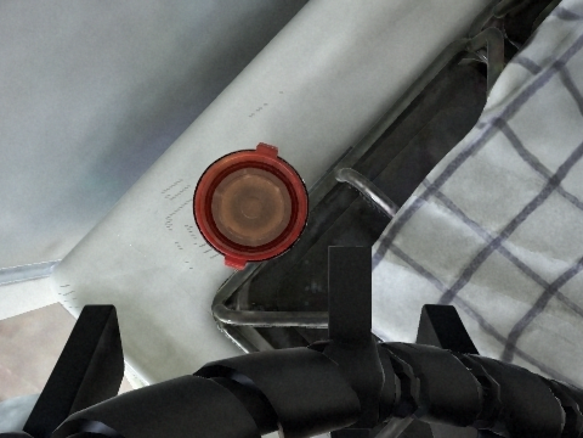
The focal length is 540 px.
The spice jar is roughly 3.9 centimeters across.
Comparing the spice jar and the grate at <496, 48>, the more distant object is the grate.
